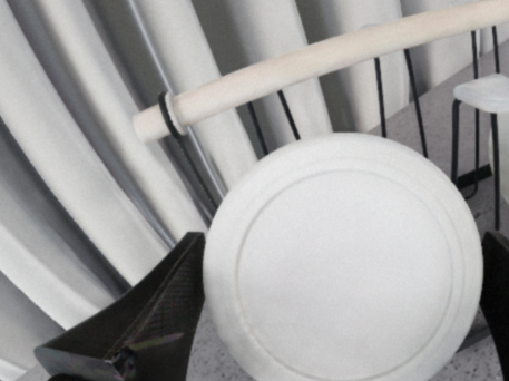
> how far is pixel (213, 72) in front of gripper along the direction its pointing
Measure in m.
About 0.181 m, forward only.
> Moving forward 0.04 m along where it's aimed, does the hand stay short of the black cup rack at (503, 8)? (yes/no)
yes
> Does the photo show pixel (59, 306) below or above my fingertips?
In the photo, pixel (59, 306) is below the fingertips.
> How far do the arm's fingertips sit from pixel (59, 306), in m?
I estimate 0.279 m.
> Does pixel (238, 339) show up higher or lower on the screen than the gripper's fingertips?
Pixel (238, 339) is lower in the camera image.
